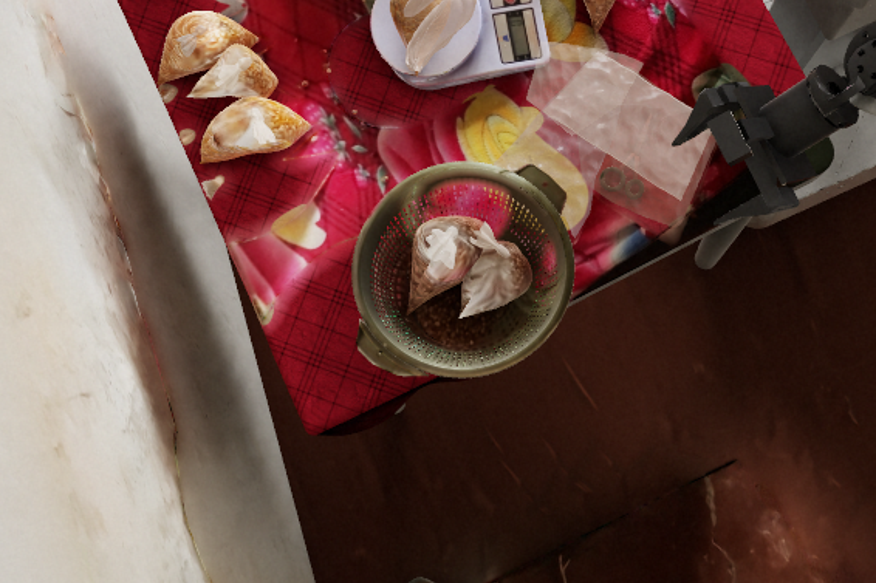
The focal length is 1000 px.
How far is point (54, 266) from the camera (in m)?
1.171
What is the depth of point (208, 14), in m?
1.288
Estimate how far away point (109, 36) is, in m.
1.639
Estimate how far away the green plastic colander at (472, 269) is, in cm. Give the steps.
Real size: about 26.2 cm
Edge pixels: (351, 269), (573, 269)
Apparent size = 573 - 351 = 222 px
Distance = focal length * real size / apparent size = 1000 * 26.2 / 222 = 118.0 cm
